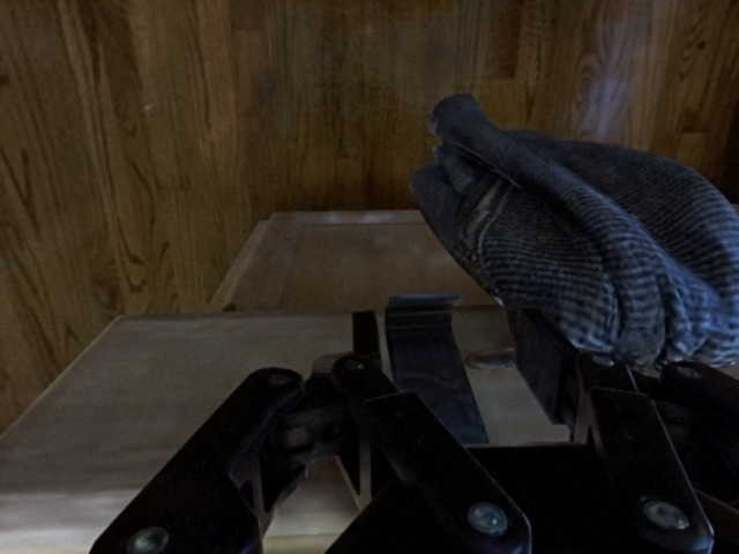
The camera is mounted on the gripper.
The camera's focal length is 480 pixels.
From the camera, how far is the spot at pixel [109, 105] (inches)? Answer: 35.1 inches.
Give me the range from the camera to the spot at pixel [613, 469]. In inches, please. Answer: 3.1 inches.
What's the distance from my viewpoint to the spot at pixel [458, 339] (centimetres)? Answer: 22.0 centimetres.
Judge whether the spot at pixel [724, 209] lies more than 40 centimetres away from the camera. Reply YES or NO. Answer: NO.
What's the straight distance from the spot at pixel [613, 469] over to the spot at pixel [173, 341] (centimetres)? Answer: 19.2 centimetres.
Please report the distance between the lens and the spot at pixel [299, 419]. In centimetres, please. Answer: 11.2 centimetres.
